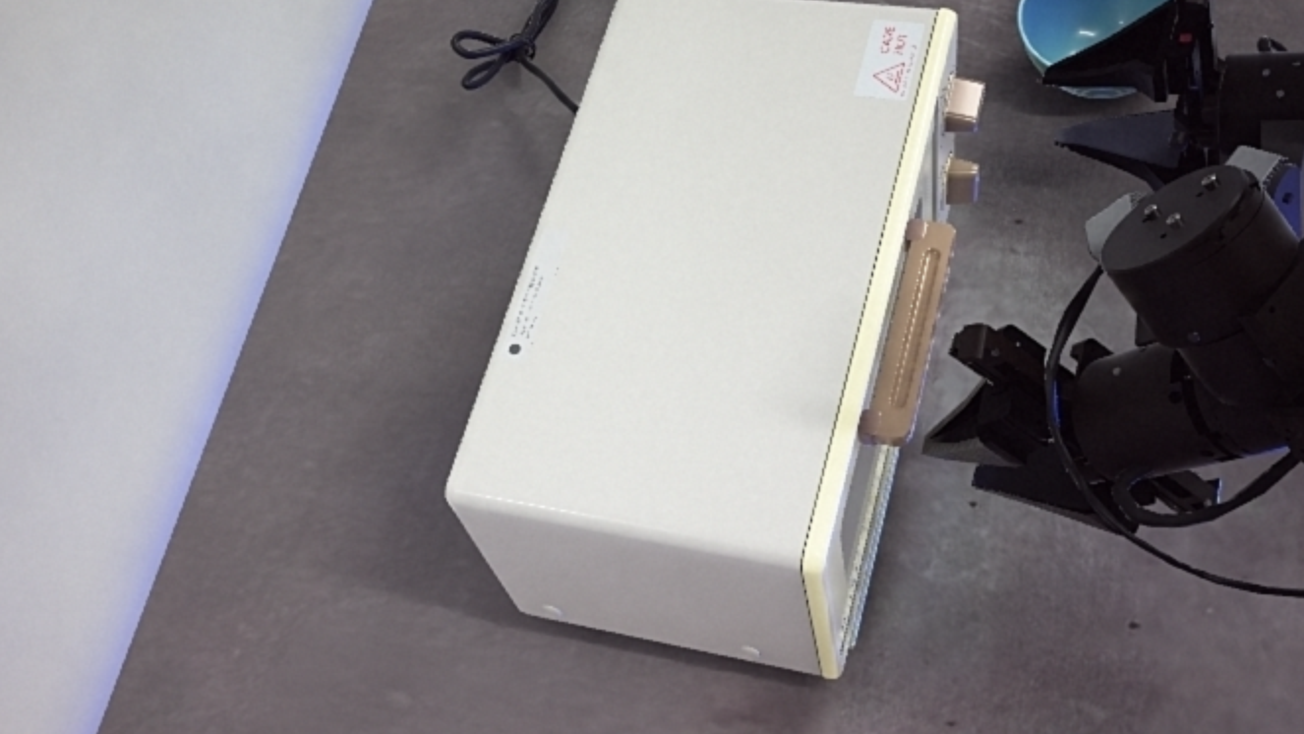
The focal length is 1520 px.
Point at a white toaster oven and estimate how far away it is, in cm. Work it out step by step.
Pixel: (807, 193)
Edge pixels: (631, 635), (805, 0)
Apparent span = sqrt((805 - 631)**2 + (635 - 0)**2) = 658 px
Actual span ~ 38.8 cm
Depth = focal length * actual span / apparent span = 1520 * 38.8 / 658 = 89.6 cm
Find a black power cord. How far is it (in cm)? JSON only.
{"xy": [520, 52], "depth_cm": 117.2}
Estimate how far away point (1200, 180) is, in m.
0.598
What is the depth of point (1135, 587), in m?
0.911
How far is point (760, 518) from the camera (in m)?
0.760
